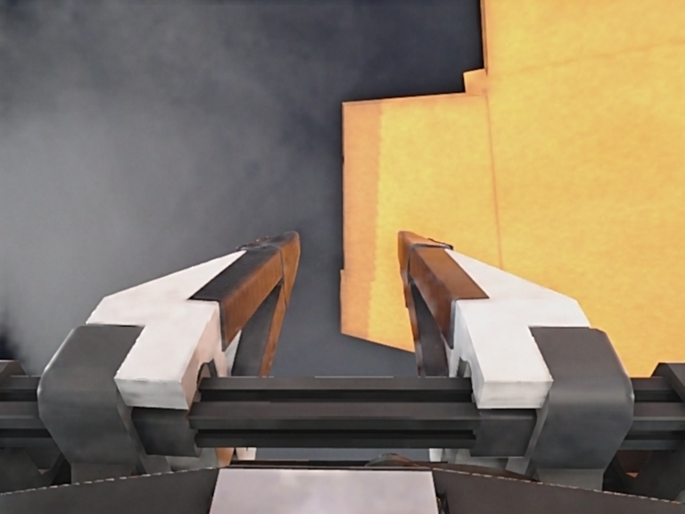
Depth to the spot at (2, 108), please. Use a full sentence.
The estimated depth of the spot at (2, 108) from the camera is 21.4 centimeters.
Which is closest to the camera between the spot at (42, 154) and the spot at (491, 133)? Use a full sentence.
Of the spot at (42, 154) and the spot at (491, 133), the one in front from the camera's view is the spot at (491, 133).
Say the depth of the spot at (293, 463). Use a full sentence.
In camera coordinates, the spot at (293, 463) has a depth of 10.6 centimeters.
